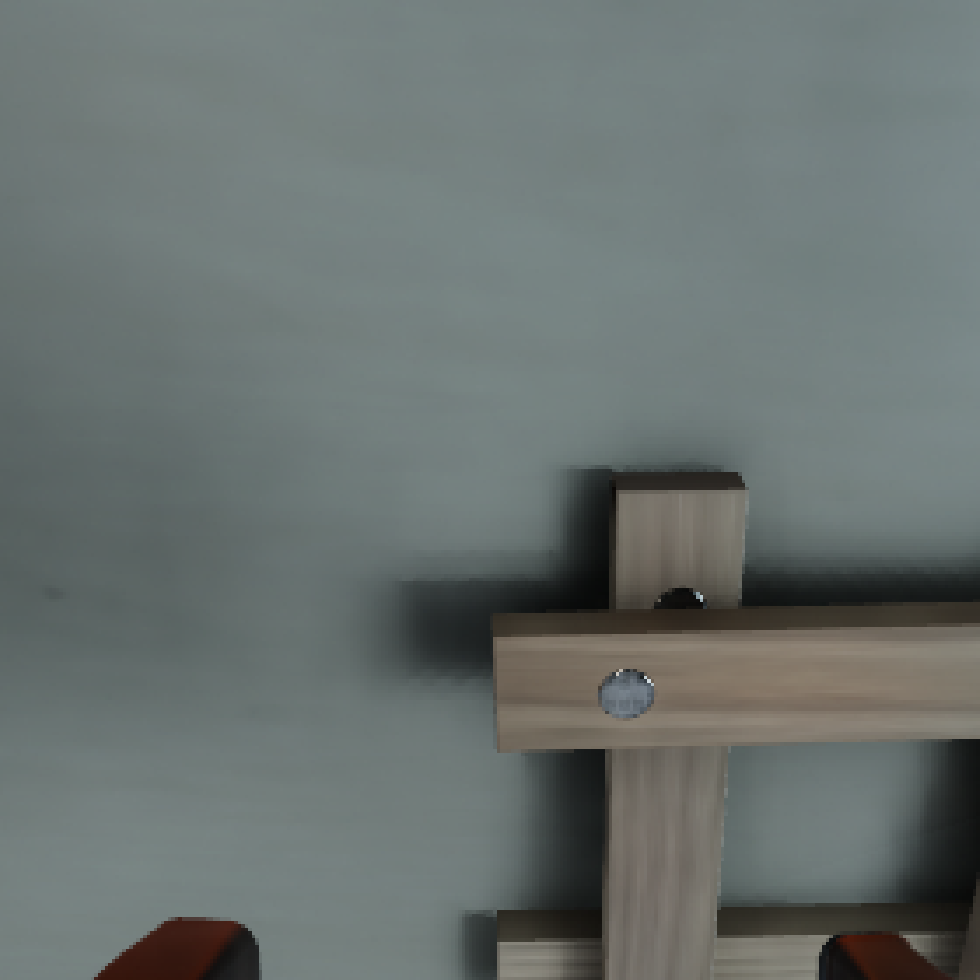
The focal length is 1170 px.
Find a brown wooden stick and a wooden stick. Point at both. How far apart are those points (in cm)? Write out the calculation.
Brown wooden stick: at (922, 656), depth ≈ 15.5 cm
Wooden stick: at (649, 936), depth ≈ 18.4 cm
Gap across the image ≈ 5.6 cm
Depth gap = 18.4 - 15.5 = 2.9 cm
Total distance = √(gap across the image² + depth gap²) = √(5.6² + 2.9²) = 6.3 cm
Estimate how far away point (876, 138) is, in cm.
13.7
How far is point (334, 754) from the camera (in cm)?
18.1
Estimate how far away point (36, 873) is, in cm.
19.2
